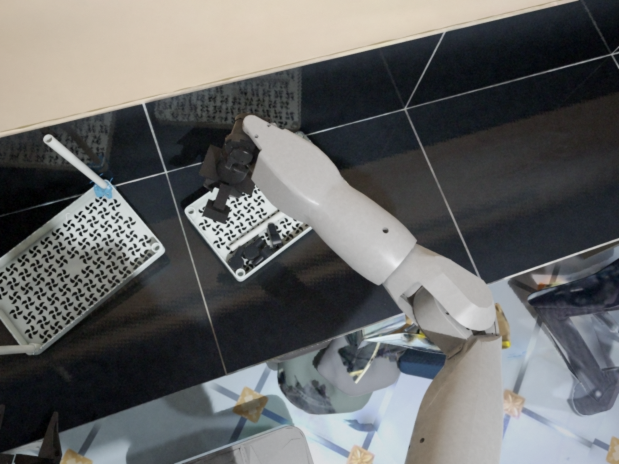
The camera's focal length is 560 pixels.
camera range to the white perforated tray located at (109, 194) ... 118cm
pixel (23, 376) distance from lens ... 110cm
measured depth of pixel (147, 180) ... 126cm
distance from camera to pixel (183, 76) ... 97cm
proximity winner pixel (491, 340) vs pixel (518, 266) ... pixel (491, 340)
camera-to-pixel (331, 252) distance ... 125cm
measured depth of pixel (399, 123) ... 137cm
